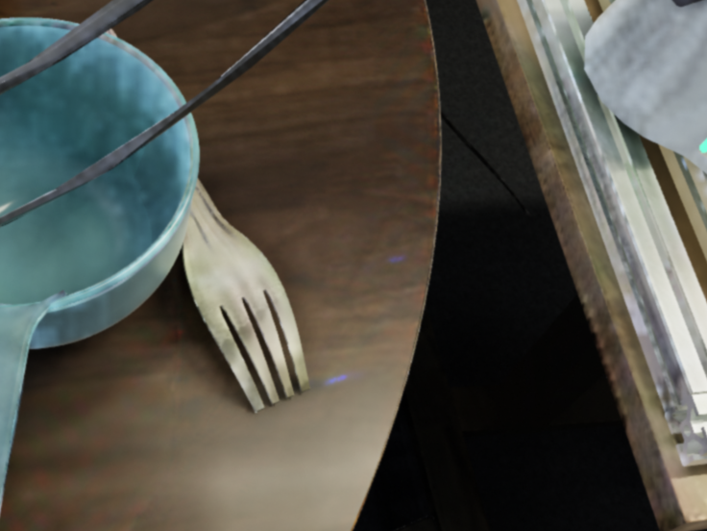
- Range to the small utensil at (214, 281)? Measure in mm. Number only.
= 267
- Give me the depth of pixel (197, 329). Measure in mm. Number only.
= 274
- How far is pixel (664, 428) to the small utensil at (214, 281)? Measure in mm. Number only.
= 382
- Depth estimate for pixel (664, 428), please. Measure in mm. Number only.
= 558
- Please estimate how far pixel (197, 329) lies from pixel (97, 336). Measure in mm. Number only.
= 30
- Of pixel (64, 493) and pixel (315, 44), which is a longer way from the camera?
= pixel (315, 44)
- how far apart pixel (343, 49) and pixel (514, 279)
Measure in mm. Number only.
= 1287
